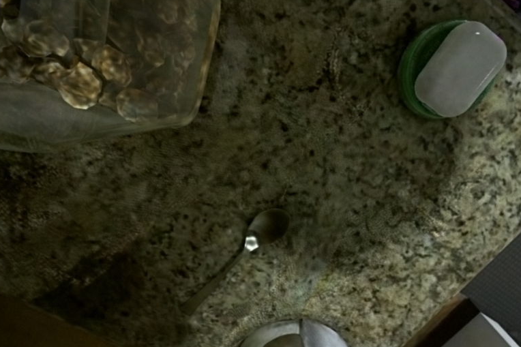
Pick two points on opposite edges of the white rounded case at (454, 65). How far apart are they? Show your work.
Actual size ~ 4.4 cm
Opposite edges: (436, 51), (484, 89)
Apparent size = sqrt((484 - 436)**2 + (89 - 51)**2) = 61 px
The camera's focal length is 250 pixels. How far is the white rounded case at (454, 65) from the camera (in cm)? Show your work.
Distance from the camera = focal length * actual size / apparent size = 250 * 4.4 / 61 = 18.0 cm
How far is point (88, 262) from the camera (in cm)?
26.0
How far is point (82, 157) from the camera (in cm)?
22.8
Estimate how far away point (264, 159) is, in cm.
23.0
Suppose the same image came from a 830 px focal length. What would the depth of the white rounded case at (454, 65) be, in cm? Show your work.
Distance from the camera = focal length * actual size / apparent size = 830 * 4.4 / 61 = 59.9 cm
